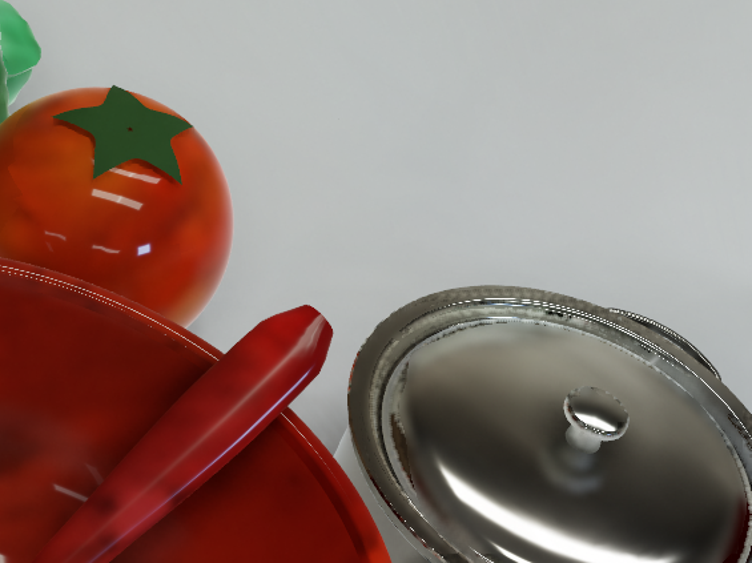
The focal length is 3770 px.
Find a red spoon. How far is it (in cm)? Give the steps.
Position in the image: (288, 344)
Opposite edges: (158, 419), (212, 476)
Apparent span = √((212 - 158)² + (476 - 419)²) = 79 px
Physical span ≈ 1.6 cm
Distance from the camera = focal length × physical span / apparent span = 3770 × 1.6 / 79 = 76.4 cm
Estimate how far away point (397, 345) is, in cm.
79.7
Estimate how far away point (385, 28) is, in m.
0.953
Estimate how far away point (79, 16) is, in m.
0.917
